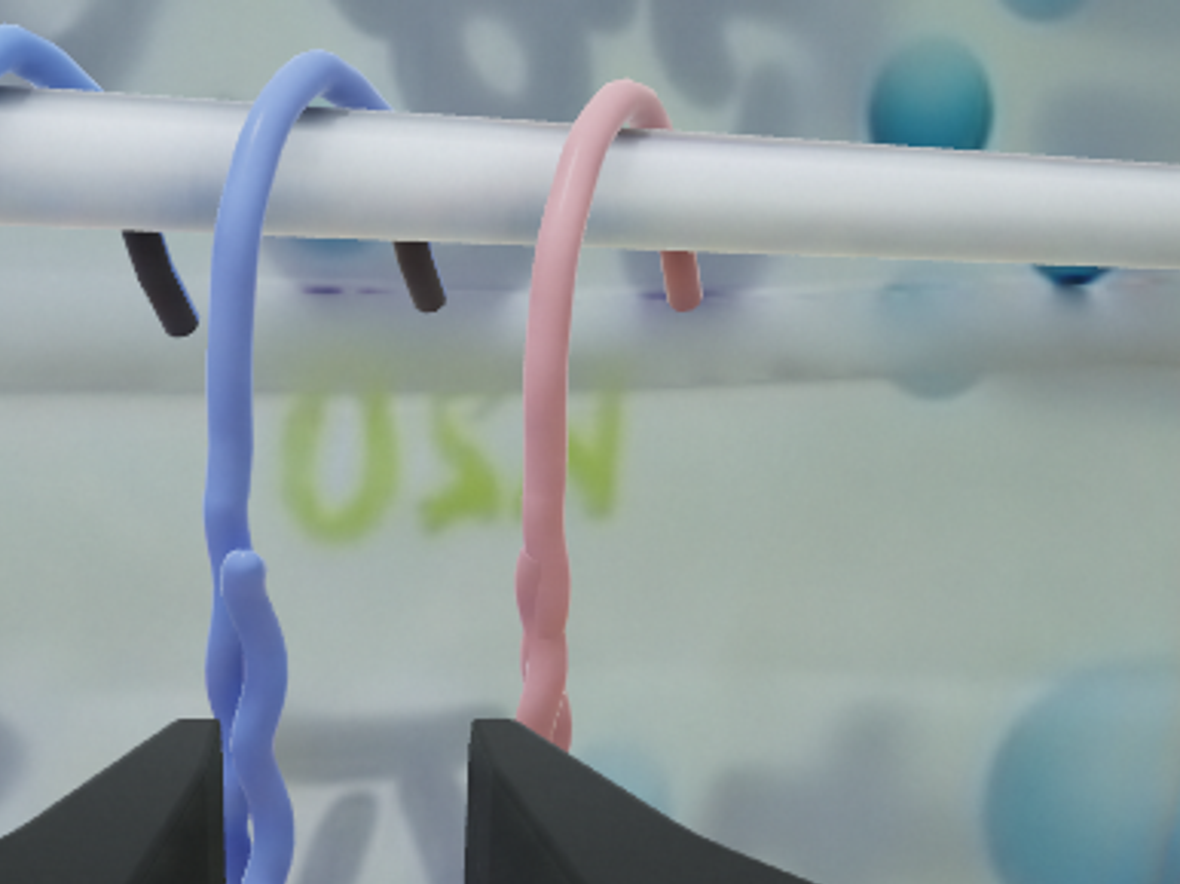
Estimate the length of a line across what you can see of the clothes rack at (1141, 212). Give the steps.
True size ≈ 1.2 cm
Edge pixels: (941, 259), (945, 149)
Size in pixels = √((945 − 941)² + (259 − 149)²) = 110 px
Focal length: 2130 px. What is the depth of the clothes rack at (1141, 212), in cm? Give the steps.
Depth = focal length × true size / size in pixels = 2130 × 1.2 / 110 = 23.2 cm
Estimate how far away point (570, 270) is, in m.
0.200
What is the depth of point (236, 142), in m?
0.191
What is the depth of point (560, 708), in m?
0.218
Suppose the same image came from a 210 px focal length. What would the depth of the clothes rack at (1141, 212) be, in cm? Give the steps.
Depth = focal length × true size / size in pixels = 210 × 1.2 / 110 = 2.3 cm
